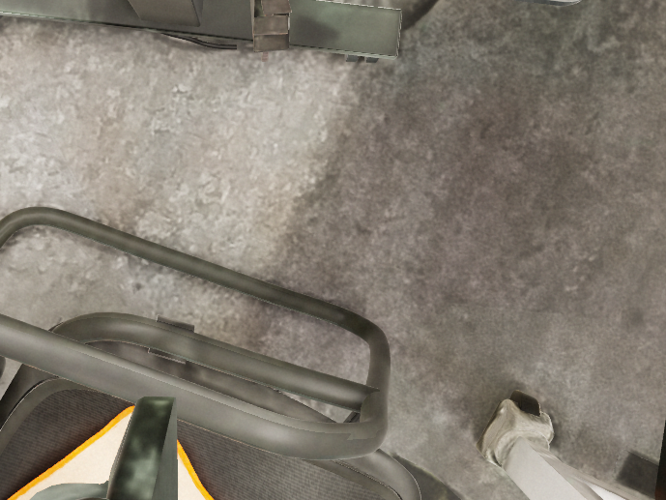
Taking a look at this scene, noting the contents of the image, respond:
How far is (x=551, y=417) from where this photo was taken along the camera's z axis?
4.288 feet

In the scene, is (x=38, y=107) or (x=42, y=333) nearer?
(x=42, y=333)

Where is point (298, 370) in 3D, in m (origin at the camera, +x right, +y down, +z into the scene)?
(-0.032, 0.109, 0.782)

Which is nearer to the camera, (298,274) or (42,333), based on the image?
(42,333)

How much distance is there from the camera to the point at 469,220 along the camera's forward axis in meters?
1.278

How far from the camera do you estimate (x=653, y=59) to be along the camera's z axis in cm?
128.9

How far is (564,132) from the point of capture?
1283mm

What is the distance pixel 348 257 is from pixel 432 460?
1.063 ft

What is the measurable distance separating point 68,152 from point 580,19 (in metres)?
0.764

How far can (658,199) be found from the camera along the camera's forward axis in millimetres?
1303

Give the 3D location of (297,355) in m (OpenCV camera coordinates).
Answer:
(-0.053, 0.154, 1.266)

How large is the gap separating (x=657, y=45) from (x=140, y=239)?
79.7 cm

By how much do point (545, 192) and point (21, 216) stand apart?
75.4 cm

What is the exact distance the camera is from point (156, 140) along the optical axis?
122.8 cm

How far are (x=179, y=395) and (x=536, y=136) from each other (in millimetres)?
846

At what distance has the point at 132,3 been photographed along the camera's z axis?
102.5 centimetres

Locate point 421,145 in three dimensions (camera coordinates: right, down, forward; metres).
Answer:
(0.128, -0.152, 1.265)

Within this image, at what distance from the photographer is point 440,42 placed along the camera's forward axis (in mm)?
1258

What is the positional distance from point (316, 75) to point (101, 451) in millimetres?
652

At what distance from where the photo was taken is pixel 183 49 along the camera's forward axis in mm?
1224
